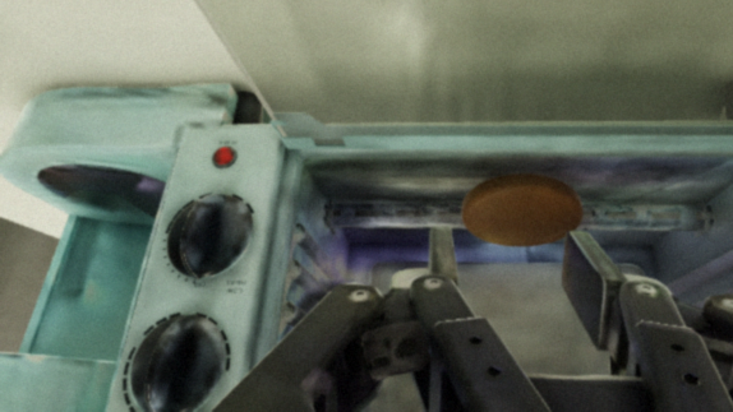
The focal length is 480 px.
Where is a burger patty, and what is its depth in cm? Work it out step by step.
Position in the image: (487, 211)
Opposite edges: (461, 209), (583, 209)
Span in pixels = 583 - 461 = 122 px
Physical span: about 6.7 cm
Depth = focal length * physical span / span in pixels = 480 * 6.7 / 122 = 26.4 cm
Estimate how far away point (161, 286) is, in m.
0.210
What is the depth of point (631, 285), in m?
0.123
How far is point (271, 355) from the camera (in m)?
0.095
